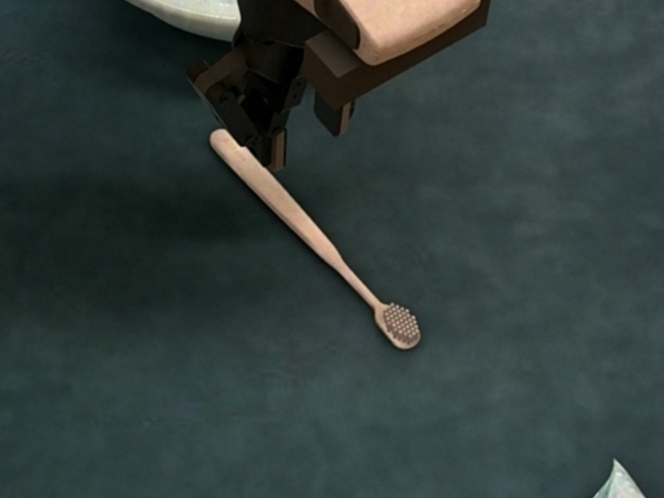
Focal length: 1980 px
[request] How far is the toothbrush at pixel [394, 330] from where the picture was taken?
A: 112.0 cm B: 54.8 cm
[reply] A
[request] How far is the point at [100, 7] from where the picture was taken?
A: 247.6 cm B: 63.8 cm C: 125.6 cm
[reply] C
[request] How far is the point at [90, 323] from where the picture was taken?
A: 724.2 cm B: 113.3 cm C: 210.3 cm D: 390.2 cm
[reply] B
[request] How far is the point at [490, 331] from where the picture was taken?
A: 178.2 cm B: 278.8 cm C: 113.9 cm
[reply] C
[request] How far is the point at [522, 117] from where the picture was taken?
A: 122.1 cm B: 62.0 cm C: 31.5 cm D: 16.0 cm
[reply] A
